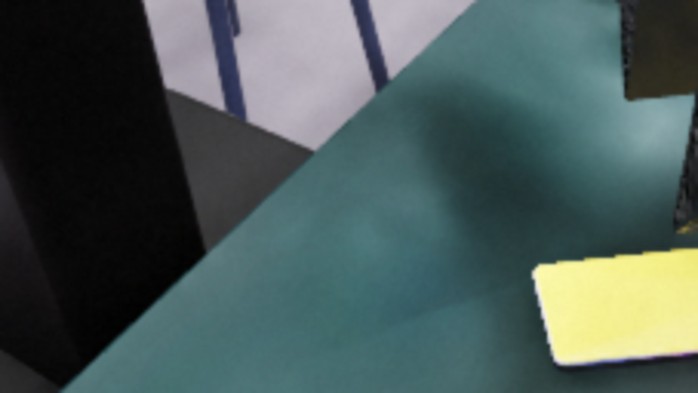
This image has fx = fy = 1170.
[INFO] pixel (662, 213) distance to camera: 20.1 inches
[INFO] further back: pixel (13, 41) or pixel (373, 105): pixel (13, 41)
[INFO] more distant: pixel (564, 317) or pixel (106, 99): pixel (106, 99)
[INFO] pixel (530, 127) camera depth: 21.9 inches
